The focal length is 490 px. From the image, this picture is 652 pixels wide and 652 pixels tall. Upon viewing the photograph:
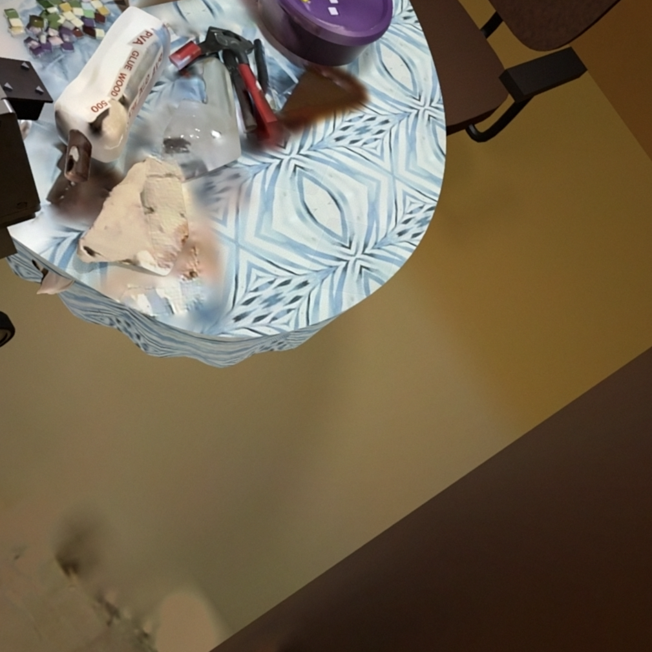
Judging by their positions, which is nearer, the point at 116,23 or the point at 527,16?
the point at 116,23

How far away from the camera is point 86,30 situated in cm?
62.8

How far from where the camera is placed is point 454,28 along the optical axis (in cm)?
137.9

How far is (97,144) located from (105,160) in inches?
1.18

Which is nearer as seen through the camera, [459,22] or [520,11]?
[520,11]

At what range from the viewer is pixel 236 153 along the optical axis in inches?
25.33

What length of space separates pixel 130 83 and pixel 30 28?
16.8cm

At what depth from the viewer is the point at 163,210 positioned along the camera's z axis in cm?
58.8

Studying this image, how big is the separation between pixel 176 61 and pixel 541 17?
3.530 ft

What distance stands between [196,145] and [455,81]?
37.59 inches

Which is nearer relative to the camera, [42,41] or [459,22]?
[42,41]

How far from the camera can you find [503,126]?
1.27 m

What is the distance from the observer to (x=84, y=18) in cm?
63.1

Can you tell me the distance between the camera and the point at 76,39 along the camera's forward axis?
61.7 cm

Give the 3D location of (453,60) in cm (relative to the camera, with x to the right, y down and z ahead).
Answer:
(34.9, -72.7, 133.5)

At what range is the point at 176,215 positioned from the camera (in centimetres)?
59.4

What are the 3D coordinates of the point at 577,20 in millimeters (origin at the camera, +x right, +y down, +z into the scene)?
(621, -757, 1210)
